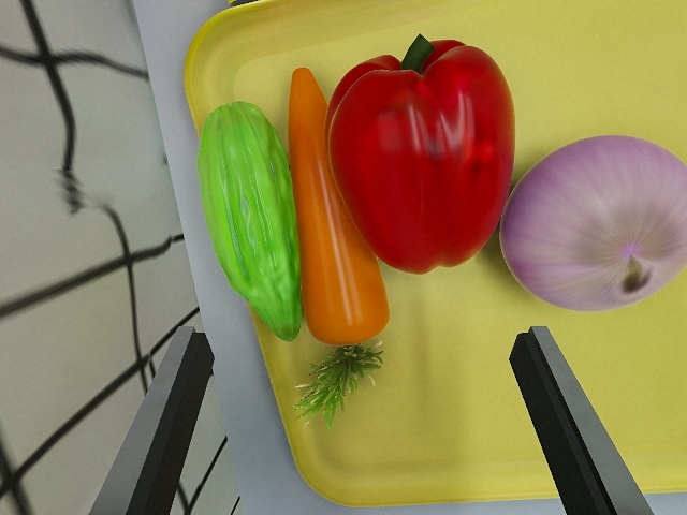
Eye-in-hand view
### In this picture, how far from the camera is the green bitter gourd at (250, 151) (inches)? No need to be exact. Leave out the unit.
7

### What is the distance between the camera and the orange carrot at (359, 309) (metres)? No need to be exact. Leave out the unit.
0.19

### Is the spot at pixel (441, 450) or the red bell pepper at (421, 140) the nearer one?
red bell pepper at (421, 140)

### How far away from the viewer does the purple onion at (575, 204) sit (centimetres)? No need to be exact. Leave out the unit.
15

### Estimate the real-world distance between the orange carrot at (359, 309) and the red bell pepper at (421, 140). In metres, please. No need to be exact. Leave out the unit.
0.09

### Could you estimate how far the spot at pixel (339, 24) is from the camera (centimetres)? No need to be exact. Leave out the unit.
21

